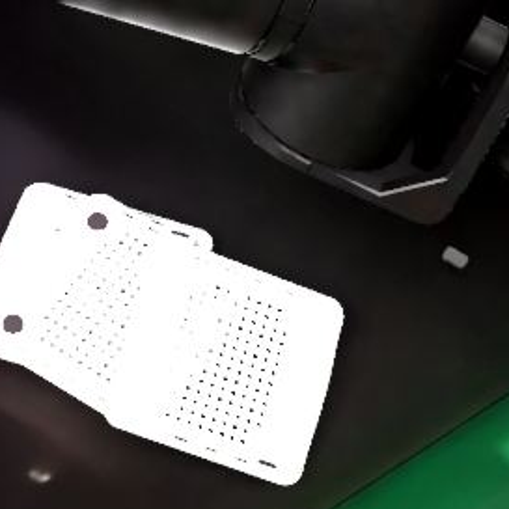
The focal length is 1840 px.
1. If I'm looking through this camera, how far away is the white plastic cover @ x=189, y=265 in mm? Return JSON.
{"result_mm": 912}
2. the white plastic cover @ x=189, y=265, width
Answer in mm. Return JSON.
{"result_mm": 102}
